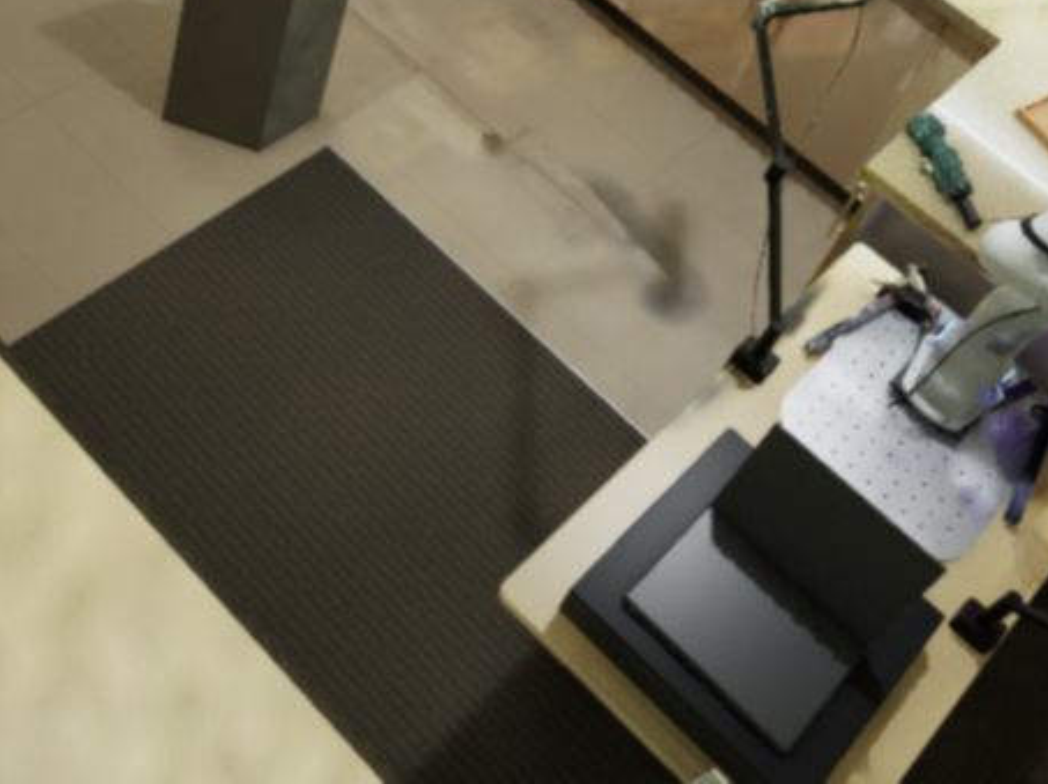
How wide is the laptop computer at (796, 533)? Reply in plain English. The laptop computer at (796, 533): about 0.34 m.
